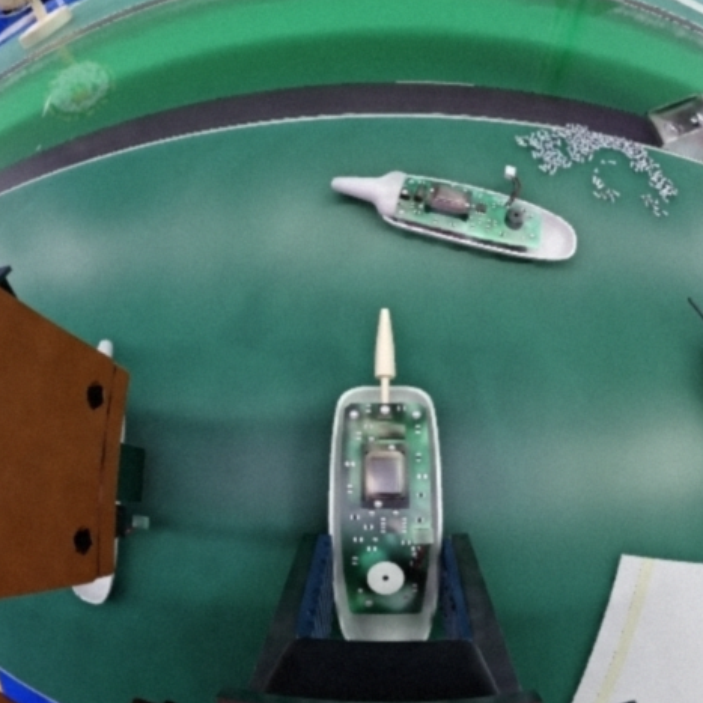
Query: What's the camera depth reading for the spot at pixel [471, 267]?
Result: 17 cm
Query: At what distance from the camera does the translucent housing at [398, 551] appear?
Result: 11 cm
Query: Which is at a greater distance from the camera, the spot at pixel [593, 32] or the spot at pixel [127, 622]?
Result: The spot at pixel [593, 32]
Query: How far is the spot at pixel [113, 643] from where the picture was taken?
Result: 13 cm
